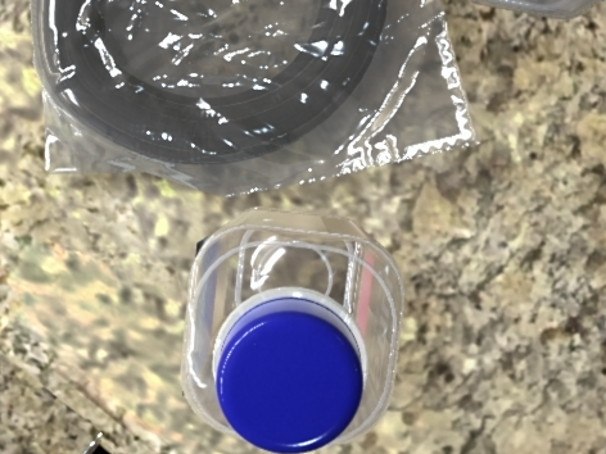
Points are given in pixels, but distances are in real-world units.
The vector from the point at (456,450) to the point at (444,298) has a length of 69mm.
The point at (507,435) lies at roughly 344mm from the camera.
Measured from the camera, the point at (456,450) is 344mm away.
The point at (552,216) appears at a camera distance of 337mm.
The point at (556,440) lies at roughly 344mm from the camera.
